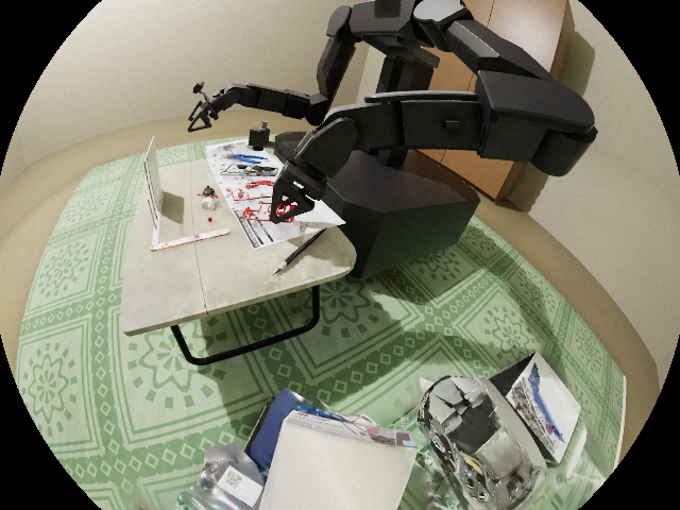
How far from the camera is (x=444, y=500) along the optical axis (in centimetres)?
26.1

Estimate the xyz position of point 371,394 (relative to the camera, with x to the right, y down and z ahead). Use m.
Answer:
(0.065, 0.289, 0.437)

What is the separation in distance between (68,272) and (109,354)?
39.7 centimetres

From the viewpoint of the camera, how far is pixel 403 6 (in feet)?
1.10

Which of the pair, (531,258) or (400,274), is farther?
(531,258)

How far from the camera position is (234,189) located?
0.47 metres

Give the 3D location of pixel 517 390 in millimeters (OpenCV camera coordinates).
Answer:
(424, 323, 397)

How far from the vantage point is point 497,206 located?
1492 mm

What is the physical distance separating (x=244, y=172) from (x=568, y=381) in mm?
1221

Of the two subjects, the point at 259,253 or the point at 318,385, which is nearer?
the point at 259,253

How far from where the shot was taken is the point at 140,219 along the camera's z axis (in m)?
0.35

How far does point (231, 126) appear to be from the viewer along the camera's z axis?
5.321 ft

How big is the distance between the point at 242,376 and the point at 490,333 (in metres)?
0.69

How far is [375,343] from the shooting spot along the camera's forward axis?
532 millimetres

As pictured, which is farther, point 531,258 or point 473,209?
point 531,258

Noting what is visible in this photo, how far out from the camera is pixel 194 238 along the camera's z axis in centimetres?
34.0

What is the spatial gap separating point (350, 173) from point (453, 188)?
376 millimetres
